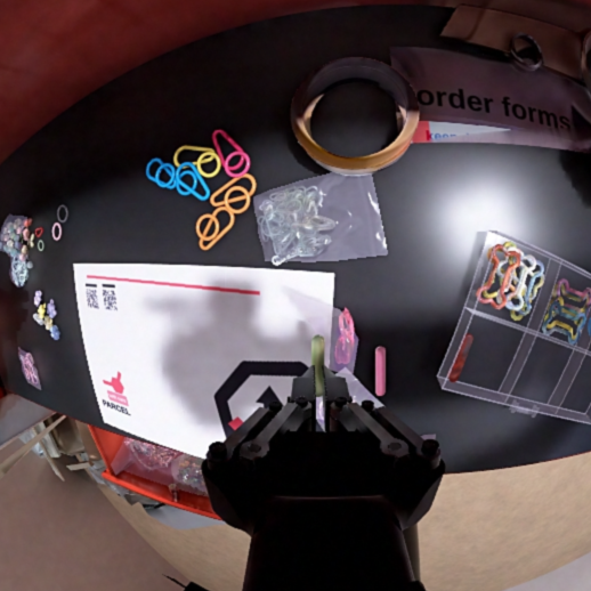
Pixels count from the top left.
**is the flat brown cardboard at pixel (462,24) nearer to camera compared to the spot at pixel (26,187)
(Y/N)**
Y

**Compare the depth of the spot at pixel (129,176) and the spot at pixel (572,137). Which is farther?**
spot at pixel (129,176)

**Where along the depth axis is the organizer box at pixel (585,390), counting from the camera (inches)? Number only.**
8.1

**The spot at pixel (396,361) vs the spot at pixel (148,406), which is nearer the lens?**
spot at pixel (396,361)

**what is distance of the spot at pixel (215,159) to the camera
[inches] Number only.**
10.1

**Give me the range from the camera to the spot at pixel (277,26). [inches] Number only.**
8.4

**Give the 3D distance separating the organizer box at pixel (585,390) and the spot at pixel (572,137). [inches] Number only.**
10.0

